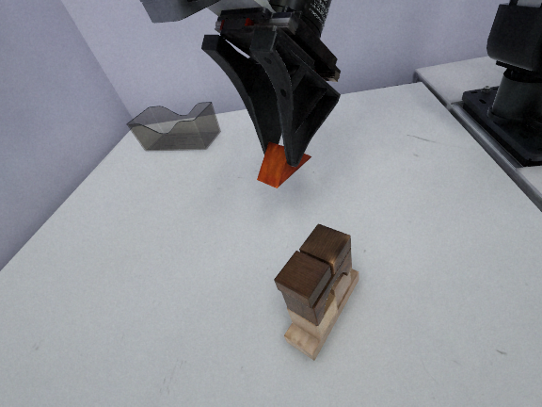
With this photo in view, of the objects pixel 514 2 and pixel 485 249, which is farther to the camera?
pixel 514 2

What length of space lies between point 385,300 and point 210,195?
0.298 metres

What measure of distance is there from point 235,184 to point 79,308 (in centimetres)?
25.4

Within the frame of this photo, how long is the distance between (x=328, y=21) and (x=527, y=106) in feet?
1.347

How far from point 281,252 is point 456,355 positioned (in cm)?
19.0

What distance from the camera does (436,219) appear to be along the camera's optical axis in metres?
0.310

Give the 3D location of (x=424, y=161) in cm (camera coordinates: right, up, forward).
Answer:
(22.7, 6.2, 38.8)

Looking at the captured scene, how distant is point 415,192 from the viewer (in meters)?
0.348

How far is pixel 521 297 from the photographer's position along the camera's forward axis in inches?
8.99

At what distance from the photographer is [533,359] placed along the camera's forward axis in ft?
0.643

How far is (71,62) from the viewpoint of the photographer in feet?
1.968

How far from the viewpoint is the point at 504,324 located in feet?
0.712

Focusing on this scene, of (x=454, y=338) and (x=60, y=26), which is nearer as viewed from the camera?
(x=454, y=338)

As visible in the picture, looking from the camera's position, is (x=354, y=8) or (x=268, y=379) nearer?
(x=268, y=379)

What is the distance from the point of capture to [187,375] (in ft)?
0.826

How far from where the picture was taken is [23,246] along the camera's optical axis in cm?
45.5

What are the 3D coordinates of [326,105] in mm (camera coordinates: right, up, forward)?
(54, 94, 260)

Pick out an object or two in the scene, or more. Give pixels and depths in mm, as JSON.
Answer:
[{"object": "dark brown wooden block", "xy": [303, 310], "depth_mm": 205}, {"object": "reddish brown triangular wooden block", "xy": [268, 173], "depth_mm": 283}, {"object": "smoky translucent plastic bin", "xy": [151, 132], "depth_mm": 564}, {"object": "long light wooden block", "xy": [302, 342], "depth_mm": 233}]
